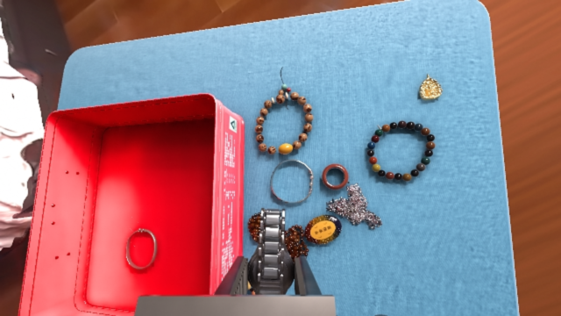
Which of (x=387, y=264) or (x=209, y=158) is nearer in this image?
(x=387, y=264)

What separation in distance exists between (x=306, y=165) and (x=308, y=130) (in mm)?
41

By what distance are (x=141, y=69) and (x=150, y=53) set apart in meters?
0.027

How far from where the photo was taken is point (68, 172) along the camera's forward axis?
302 millimetres

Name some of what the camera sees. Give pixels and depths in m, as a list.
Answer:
- tangled necklace (345,206): 0.251 m
- silver wristwatch (276,260): 0.144 m
- gold pendant (426,92): 0.249 m
- red brown ring (324,178): 0.255 m
- multicolour bead bracelet (431,145): 0.236 m
- tan bead bracelet (295,96): 0.276 m

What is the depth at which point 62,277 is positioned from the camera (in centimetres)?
29.1

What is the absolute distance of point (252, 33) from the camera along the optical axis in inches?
12.32

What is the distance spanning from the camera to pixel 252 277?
148 millimetres

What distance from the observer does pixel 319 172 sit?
0.266m

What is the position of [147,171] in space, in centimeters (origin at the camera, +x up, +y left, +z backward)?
(-1.9, 18.3, -32.0)

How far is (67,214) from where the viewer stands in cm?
29.9

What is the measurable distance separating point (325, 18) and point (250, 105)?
0.472 ft

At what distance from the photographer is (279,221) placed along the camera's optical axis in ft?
0.492

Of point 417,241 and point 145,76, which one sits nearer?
point 417,241

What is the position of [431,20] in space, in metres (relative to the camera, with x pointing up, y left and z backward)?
(0.154, -0.170, -0.261)

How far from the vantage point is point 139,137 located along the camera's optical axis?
13.04 inches

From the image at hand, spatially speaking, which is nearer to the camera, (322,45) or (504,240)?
(504,240)

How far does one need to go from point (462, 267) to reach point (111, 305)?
413 millimetres
